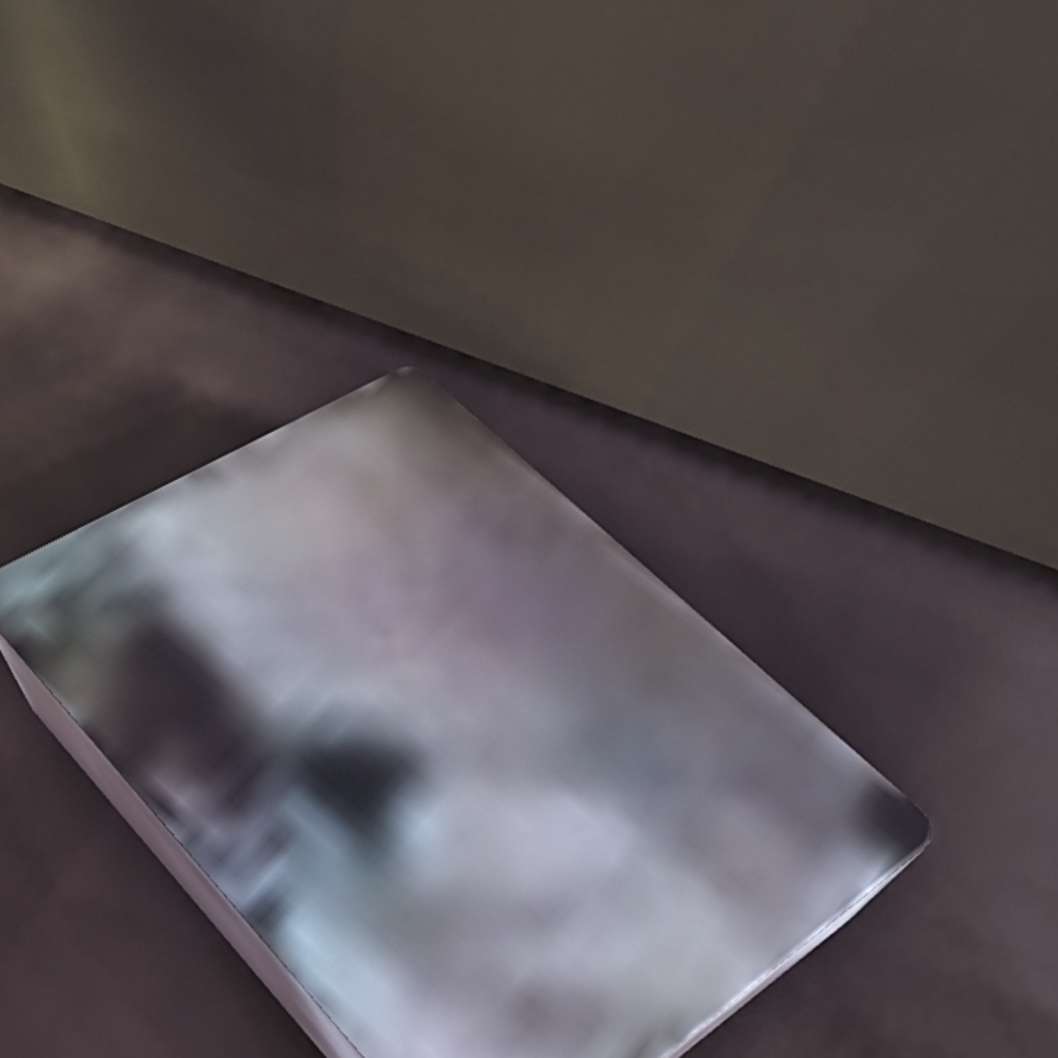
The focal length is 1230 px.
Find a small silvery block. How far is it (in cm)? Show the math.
Location: (327, 786)
Edge pixels: (221, 458), (708, 1033)
Apparent size = √((708 − 221)² + (1033 − 458)²) = 754 px
Physical size ≈ 9.7 cm
Distance = focal length × physical size ÷ apparent size = 1230 × 9.7 ÷ 754 = 15.8 cm
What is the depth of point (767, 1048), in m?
0.172
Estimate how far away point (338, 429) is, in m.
0.175
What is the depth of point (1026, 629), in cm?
20.1
